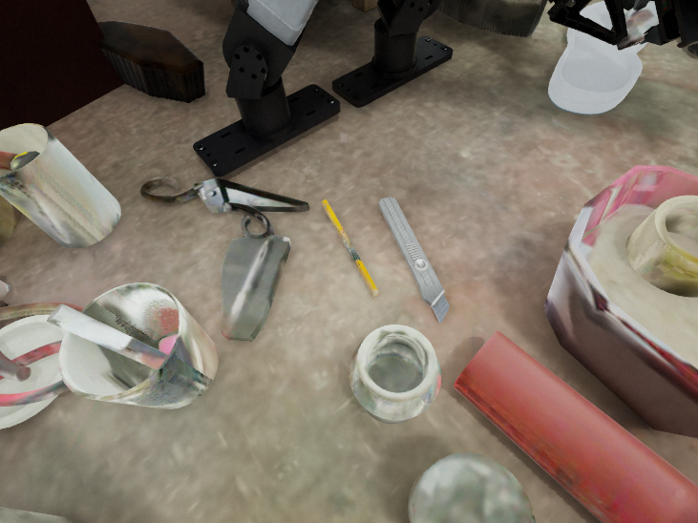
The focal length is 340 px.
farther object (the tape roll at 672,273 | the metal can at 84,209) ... the metal can
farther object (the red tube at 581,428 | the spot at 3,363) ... the spot at 3,363
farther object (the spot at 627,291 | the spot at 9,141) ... the spot at 9,141
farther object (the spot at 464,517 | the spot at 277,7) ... the spot at 277,7
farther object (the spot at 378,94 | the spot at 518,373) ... the spot at 378,94
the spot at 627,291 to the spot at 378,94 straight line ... 402 mm
